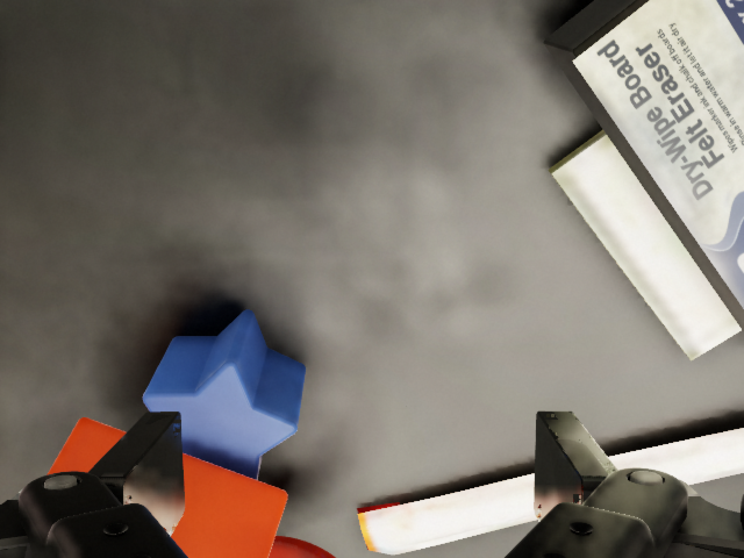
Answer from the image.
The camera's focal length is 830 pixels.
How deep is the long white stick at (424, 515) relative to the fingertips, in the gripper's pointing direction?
10.0 centimetres

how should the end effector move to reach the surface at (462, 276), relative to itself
3.1 centimetres to the right, 2.5 centimetres up, 8.9 centimetres forward

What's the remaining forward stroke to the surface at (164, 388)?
5.6 centimetres

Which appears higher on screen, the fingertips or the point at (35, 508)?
the fingertips

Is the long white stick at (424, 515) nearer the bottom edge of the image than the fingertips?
yes

